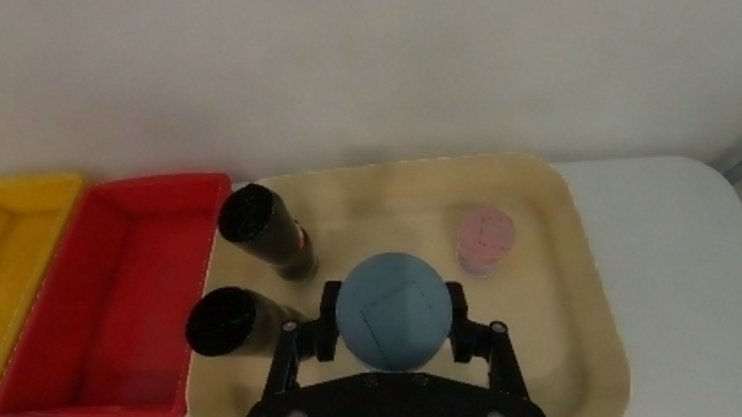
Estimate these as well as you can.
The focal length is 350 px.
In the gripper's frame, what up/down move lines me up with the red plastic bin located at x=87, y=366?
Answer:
down by 21.3 cm
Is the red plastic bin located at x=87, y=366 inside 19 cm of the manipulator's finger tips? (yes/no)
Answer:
no
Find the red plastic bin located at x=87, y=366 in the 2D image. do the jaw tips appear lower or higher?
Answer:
higher
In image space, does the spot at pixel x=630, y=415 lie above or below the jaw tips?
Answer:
below
